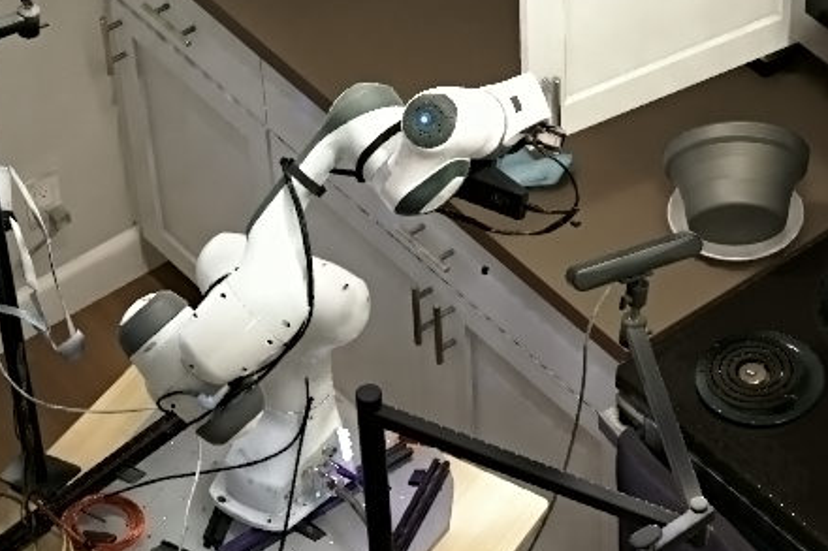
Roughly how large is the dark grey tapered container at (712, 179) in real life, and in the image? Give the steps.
Physical span ≈ 18.6 cm
Opposite edges: (671, 183), (797, 183)
Span in pixels = 797 - 671 = 126 px
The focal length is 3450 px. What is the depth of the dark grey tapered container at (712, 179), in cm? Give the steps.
Depth = focal length × physical span / span in pixels = 3450 × 18.6 / 126 = 509.3 cm
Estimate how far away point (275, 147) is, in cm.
564.4
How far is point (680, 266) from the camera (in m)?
5.103
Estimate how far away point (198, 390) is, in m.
4.382
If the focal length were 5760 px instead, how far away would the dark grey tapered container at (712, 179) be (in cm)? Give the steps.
Depth = focal length × physical span / span in pixels = 5760 × 18.6 / 126 = 850.3 cm
